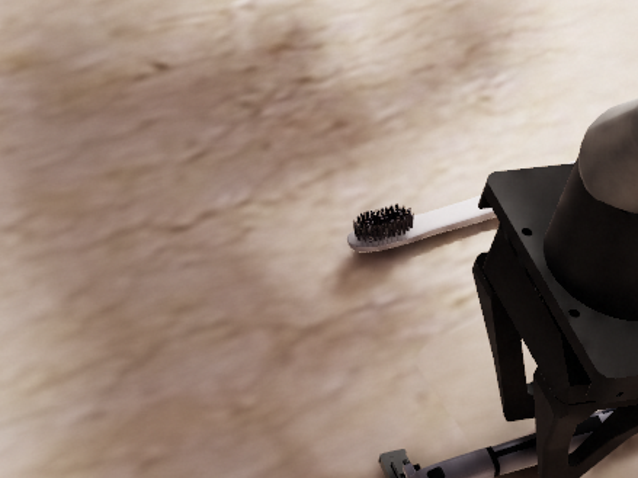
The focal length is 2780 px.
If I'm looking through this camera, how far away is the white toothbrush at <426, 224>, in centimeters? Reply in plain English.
Maybe 113.1cm.

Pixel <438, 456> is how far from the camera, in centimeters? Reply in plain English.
106.7cm from the camera.

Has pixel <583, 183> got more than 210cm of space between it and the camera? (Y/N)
N

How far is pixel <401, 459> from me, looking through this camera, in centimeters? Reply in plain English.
Around 106.1cm.

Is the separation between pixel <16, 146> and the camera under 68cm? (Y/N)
N

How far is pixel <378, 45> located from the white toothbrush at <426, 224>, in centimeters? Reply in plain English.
approx 10.9cm

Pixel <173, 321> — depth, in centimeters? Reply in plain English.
111.3cm or so.

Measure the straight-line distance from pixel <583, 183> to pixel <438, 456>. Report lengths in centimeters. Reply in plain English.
Just about 16.4cm.

